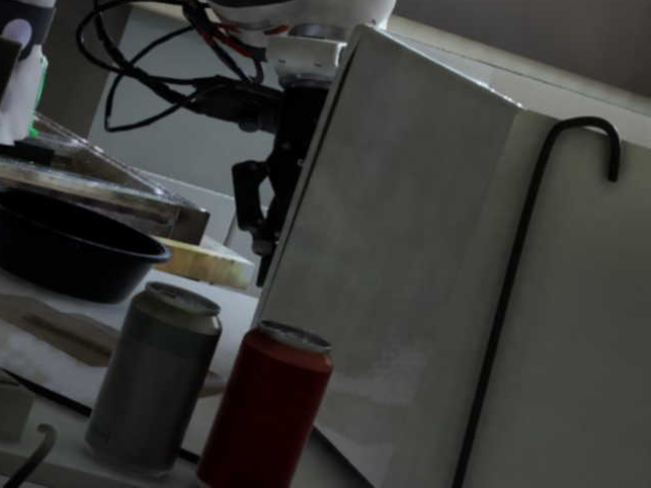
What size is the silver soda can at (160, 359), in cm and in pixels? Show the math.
True size ~ 13.4 cm
Edge pixels: (122, 469), (185, 289)
Size in pixels = sqrt((185 - 122)**2 + (469 - 289)**2) = 191 px
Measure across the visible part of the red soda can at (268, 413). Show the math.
True size ~ 6.5 cm
Edge pixels: (221, 397), (311, 429)
Size in pixels = sqrt((311 - 221)**2 + (429 - 397)**2) = 96 px
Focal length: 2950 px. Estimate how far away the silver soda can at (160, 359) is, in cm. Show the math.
Distance = focal length * true size / size in pixels = 2950 * 13.4 / 191 = 207.0 cm
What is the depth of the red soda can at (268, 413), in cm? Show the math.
Distance = focal length * true size / size in pixels = 2950 * 6.5 / 96 = 199.7 cm
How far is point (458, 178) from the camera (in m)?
2.148
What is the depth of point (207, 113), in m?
2.622
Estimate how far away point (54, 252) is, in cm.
251.4
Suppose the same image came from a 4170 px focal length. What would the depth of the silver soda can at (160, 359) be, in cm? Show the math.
Distance = focal length * true size / size in pixels = 4170 * 13.4 / 191 = 292.6 cm
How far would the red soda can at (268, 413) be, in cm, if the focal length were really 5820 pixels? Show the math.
Distance = focal length * true size / size in pixels = 5820 * 6.5 / 96 = 394.1 cm
